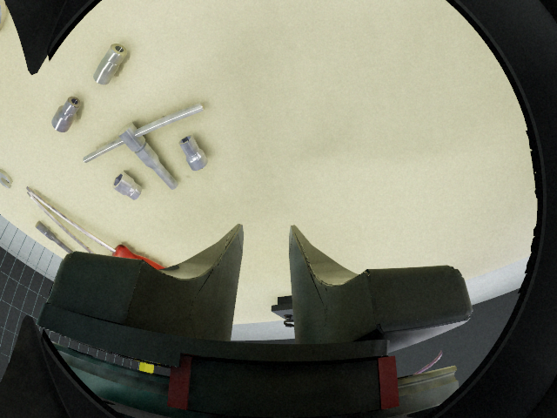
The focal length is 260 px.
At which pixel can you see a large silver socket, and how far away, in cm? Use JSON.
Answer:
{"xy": [70, 110], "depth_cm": 13.2}

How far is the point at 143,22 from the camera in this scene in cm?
10.5

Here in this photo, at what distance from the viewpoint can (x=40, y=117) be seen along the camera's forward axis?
144mm

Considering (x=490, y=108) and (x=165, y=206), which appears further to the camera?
(x=165, y=206)

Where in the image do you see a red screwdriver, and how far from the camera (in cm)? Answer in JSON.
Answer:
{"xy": [35, 200], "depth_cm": 22.2}

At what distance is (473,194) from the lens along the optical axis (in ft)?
0.692

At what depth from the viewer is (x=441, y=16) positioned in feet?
0.316

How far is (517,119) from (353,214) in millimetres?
177

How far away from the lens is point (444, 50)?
0.113m

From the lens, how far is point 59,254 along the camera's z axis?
35.5 cm

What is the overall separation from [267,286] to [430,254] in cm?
24.2

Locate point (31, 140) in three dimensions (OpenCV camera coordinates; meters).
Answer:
(-0.235, -0.065, 0.161)

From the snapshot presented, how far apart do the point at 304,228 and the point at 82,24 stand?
0.255m

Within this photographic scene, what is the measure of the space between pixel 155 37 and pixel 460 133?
0.716 feet

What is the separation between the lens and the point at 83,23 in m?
0.097

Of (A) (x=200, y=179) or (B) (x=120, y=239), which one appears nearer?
(A) (x=200, y=179)

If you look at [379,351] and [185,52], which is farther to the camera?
[185,52]

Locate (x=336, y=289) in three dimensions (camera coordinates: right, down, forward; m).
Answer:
(0.012, 0.017, 0.053)

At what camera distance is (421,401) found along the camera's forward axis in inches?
1.14
